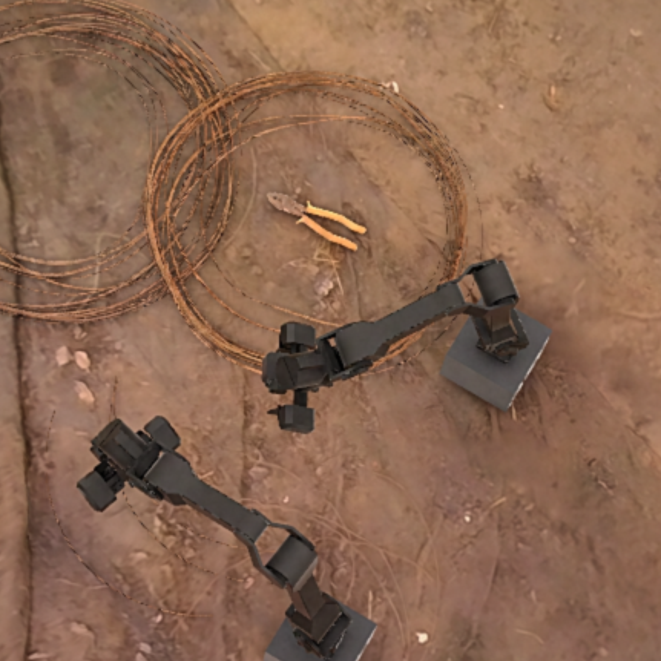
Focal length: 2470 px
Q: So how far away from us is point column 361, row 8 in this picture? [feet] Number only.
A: 15.5
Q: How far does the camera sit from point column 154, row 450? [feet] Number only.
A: 13.1
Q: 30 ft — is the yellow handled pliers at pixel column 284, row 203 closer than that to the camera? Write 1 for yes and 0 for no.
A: 1
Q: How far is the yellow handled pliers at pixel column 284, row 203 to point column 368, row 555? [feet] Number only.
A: 2.2
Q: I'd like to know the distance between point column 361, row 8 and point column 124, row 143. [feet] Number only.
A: 1.7
